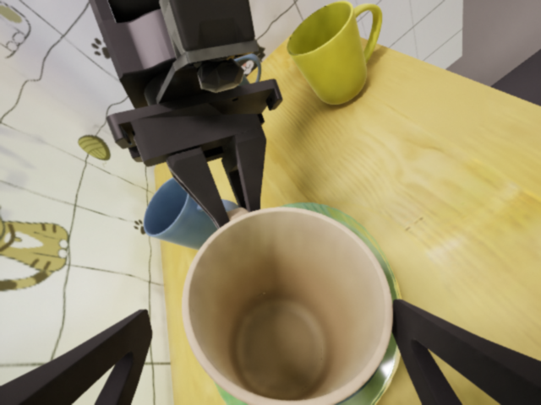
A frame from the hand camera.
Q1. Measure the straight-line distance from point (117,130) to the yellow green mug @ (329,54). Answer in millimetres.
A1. The distance is about 263 mm.

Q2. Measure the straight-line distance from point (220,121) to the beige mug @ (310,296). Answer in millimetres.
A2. The distance is about 136 mm.

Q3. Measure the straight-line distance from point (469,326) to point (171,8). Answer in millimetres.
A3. The distance is about 268 mm.

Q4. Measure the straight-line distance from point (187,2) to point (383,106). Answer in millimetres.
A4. The distance is about 318 mm.

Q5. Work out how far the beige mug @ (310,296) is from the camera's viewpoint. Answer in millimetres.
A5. 184 mm or so.

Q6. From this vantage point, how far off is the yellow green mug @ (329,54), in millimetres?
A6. About 298 mm.

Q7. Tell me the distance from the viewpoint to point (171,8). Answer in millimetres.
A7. Its depth is about 74 mm.

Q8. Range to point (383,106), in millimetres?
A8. I'd estimate 332 mm.

